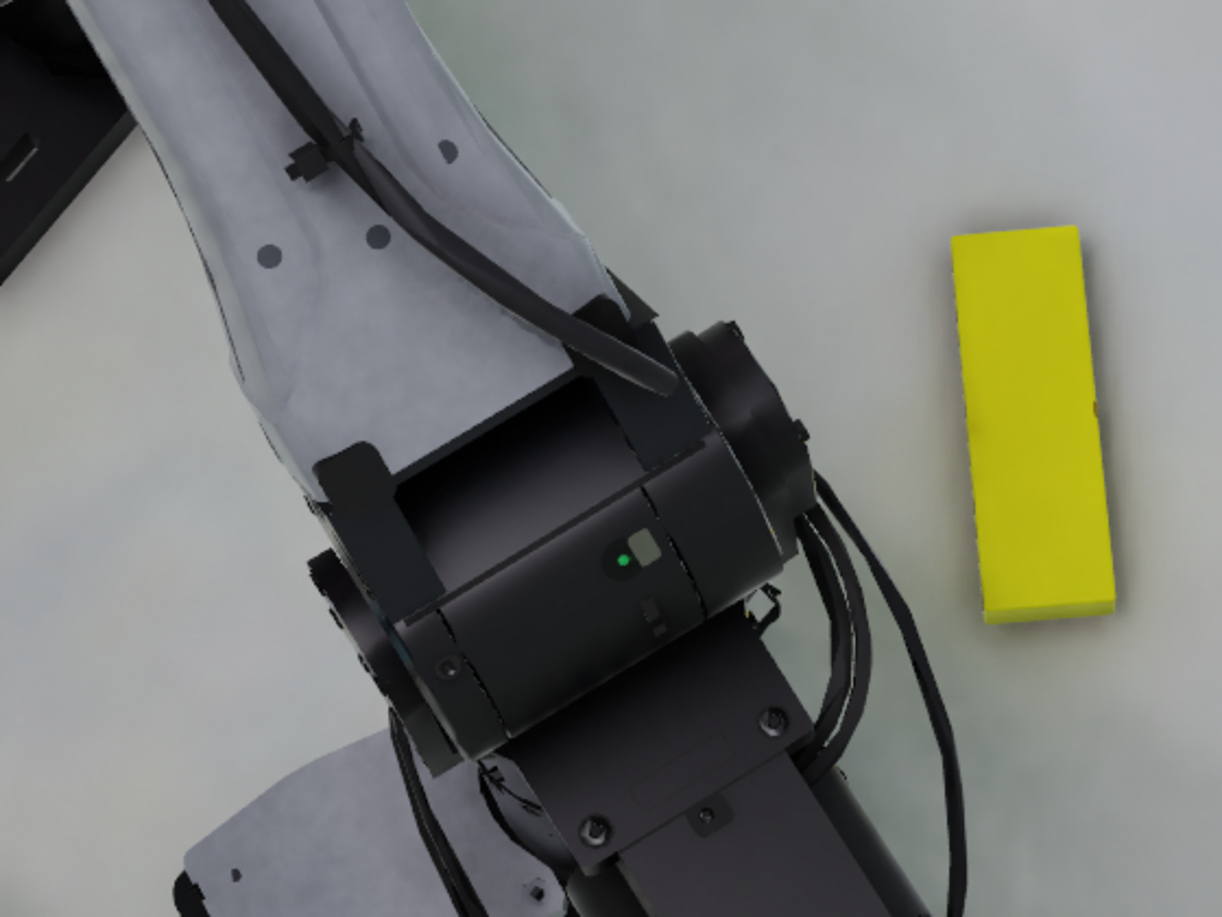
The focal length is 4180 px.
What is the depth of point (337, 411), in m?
0.70
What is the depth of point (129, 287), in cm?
104.3
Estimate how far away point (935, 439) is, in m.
1.01
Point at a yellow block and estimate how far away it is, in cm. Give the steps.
Position in the image: (1055, 498)
Opposite edges: (1015, 229), (1050, 619)
Apparent size = √((1050 − 1015)² + (619 − 229)²) = 392 px
Real size ≈ 9.8 cm
Depth = focal length × real size ÷ apparent size = 4180 × 9.8 ÷ 392 = 104.5 cm
